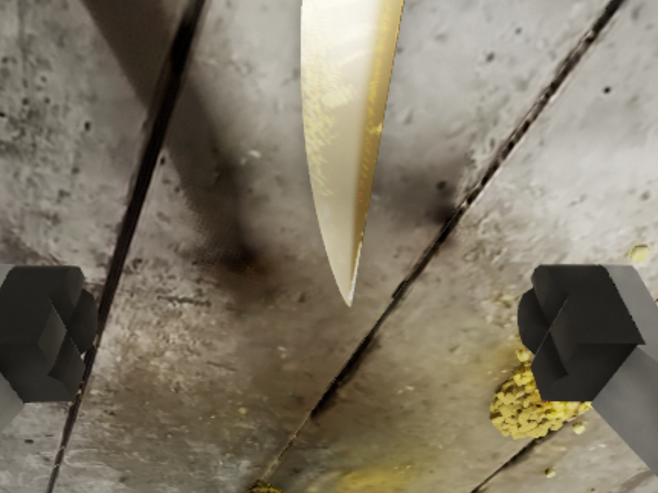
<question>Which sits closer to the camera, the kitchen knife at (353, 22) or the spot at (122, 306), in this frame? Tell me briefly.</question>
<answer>It's the kitchen knife at (353, 22).</answer>
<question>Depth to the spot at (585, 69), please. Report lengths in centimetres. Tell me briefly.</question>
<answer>The depth is 13.2 centimetres.</answer>
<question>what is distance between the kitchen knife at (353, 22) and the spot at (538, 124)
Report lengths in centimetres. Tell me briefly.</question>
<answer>I'd say 5.6 centimetres.</answer>
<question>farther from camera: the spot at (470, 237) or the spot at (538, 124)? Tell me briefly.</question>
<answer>The spot at (470, 237) is farther.</answer>
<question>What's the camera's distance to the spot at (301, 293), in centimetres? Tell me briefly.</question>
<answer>Somewhere near 17.5 centimetres.</answer>
